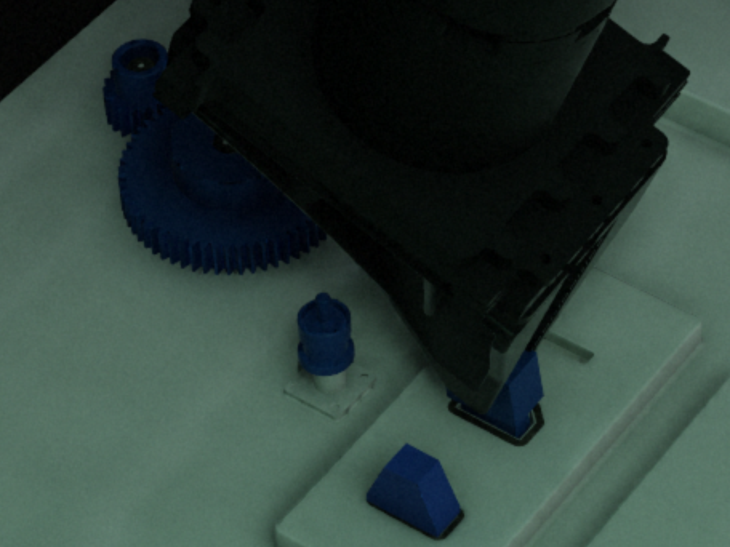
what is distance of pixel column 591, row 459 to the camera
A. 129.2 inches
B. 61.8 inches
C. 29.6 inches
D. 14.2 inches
C

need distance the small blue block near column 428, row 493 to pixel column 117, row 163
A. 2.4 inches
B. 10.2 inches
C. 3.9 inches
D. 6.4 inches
D

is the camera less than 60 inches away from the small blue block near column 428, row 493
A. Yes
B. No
A

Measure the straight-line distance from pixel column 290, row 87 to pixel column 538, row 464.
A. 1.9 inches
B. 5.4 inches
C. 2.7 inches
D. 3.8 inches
B

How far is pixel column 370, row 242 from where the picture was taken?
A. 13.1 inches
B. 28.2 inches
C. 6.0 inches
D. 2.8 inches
B

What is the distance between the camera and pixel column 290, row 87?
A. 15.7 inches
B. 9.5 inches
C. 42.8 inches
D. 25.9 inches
D

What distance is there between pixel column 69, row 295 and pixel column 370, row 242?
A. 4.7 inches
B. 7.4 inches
A

